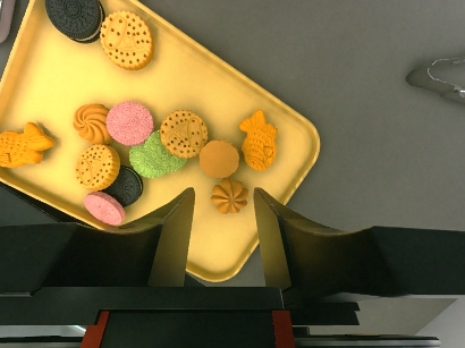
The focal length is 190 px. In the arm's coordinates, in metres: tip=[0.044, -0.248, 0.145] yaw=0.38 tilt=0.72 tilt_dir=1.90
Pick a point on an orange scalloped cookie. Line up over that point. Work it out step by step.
Orange scalloped cookie: pixel (227, 197)
Spot straight below the gripper: (221, 173)
Offset right in the picture ≈ 0.006 m
Offset up in the picture ≈ -0.028 m
Picture right, in the arm's axes = (cos(yaw), sin(yaw)) = (cos(0.38), sin(0.38)) = (0.929, 0.371)
Picture up, in the arm's axes = (-sin(yaw), cos(yaw)) = (-0.371, 0.929)
Move = offset right × picture right + offset up × picture up = 0.006 × (0.929, 0.371) + (-0.028) × (-0.371, 0.929) = (0.016, -0.024) m
New position = tip + move = (0.044, -0.248) + (0.016, -0.024) = (0.060, -0.272) m
Distance to move = √(0.016² + (-0.024)²) = 0.029 m
Lined up to begin with (within 0.02 m)? 0.029 ≥ 0.02, so no
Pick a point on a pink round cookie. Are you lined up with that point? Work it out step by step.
Pink round cookie: pixel (95, 201)
Spot straight below the gripper: (221, 173)
Offset right in the picture ≈ -0.132 m
Offset up in the picture ≈ -0.028 m
Picture right, in the arm's axes = (cos(yaw), sin(yaw)) = (cos(0.38), sin(0.38)) = (0.929, 0.371)
Picture up, in the arm's axes = (-sin(yaw), cos(yaw)) = (-0.371, 0.929)
Move = offset right × picture right + offset up × picture up = -0.132 × (0.929, 0.371) + (-0.028) × (-0.371, 0.929) = (-0.112, -0.075) m
New position = tip + move = (0.044, -0.248) + (-0.112, -0.075) = (-0.068, -0.323) m
Distance to move = √((-0.112)² + (-0.075)²) = 0.135 m
Lined up (within 0.02 m)? 0.135 ≥ 0.02, so no
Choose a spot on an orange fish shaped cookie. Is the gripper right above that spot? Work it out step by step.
Orange fish shaped cookie: pixel (24, 145)
Spot straight below the gripper: (221, 173)
Offset right in the picture ≈ -0.196 m
Offset up in the picture ≈ 0.029 m
Picture right, in the arm's axes = (cos(yaw), sin(yaw)) = (cos(0.38), sin(0.38)) = (0.929, 0.371)
Picture up, in the arm's axes = (-sin(yaw), cos(yaw)) = (-0.371, 0.929)
Move = offset right × picture right + offset up × picture up = -0.196 × (0.929, 0.371) + 0.029 × (-0.371, 0.929) = (-0.193, -0.046) m
New position = tip + move = (0.044, -0.248) + (-0.193, -0.046) = (-0.149, -0.294) m
Distance to move = √((-0.193)² + (-0.046)²) = 0.198 m
Lined up (within 0.02 m)? 0.198 ≥ 0.02, so no
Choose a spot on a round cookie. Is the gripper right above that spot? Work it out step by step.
Round cookie: pixel (218, 163)
Spot straight below the gripper: (221, 173)
Offset right in the picture ≈ -0.004 m
Offset up in the picture ≈ 0.010 m
Picture right, in the arm's axes = (cos(yaw), sin(yaw)) = (cos(0.38), sin(0.38)) = (0.929, 0.371)
Picture up, in the arm's axes = (-sin(yaw), cos(yaw)) = (-0.371, 0.929)
Move = offset right × picture right + offset up × picture up = -0.004 × (0.929, 0.371) + 0.010 × (-0.371, 0.929) = (-0.007, 0.008) m
New position = tip + move = (0.044, -0.248) + (-0.007, 0.008) = (0.037, -0.240) m
Distance to move = √((-0.007)² + 0.008²) = 0.011 m
Lined up (within 0.02 m)? 0.011 < 0.02, so yes
